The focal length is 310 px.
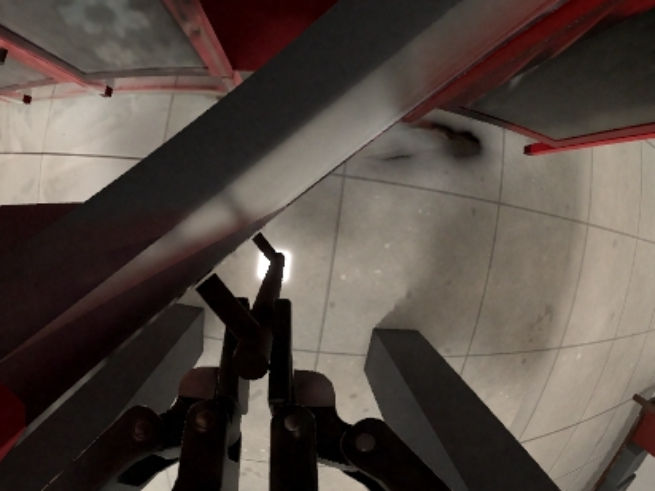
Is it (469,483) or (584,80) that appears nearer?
(469,483)

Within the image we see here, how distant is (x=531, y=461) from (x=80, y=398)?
1.824ft

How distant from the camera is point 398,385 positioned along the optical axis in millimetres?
491

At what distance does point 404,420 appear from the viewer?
433 mm

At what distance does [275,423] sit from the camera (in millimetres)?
70

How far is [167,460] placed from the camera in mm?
74

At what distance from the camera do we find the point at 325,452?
0.070m

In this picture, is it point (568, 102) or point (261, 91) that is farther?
point (568, 102)

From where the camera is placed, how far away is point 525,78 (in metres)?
0.321

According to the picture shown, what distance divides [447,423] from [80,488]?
426 millimetres

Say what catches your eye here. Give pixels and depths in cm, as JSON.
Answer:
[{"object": "cabinet door", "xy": [563, 97], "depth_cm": 33.2}]

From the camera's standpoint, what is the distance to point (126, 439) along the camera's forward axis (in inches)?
2.33

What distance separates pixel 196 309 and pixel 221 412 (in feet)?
2.053

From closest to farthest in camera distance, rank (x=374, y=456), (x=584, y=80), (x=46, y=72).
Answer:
(x=374, y=456) < (x=584, y=80) < (x=46, y=72)

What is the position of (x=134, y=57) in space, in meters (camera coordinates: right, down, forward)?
(-0.311, -0.307, 0.370)

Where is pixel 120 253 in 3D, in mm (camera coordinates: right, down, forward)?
(-19, 1, 24)

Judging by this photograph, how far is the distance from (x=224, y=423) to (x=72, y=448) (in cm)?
29.5

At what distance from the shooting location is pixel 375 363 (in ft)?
2.064
